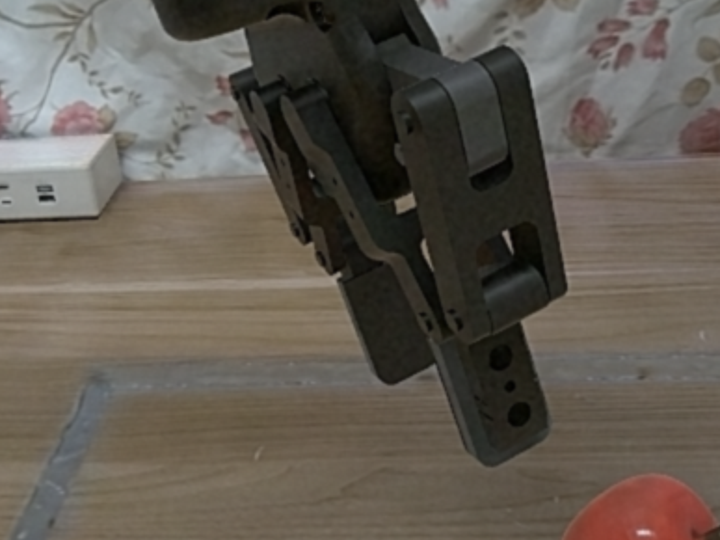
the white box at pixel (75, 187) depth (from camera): 0.693 m.
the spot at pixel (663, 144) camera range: 0.744 m.
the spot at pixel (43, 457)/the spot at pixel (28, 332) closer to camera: The spot at pixel (43, 457).
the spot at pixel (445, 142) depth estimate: 0.179 m.
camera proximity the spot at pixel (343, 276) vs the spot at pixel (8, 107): The spot at pixel (343, 276).
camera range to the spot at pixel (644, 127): 0.731 m.
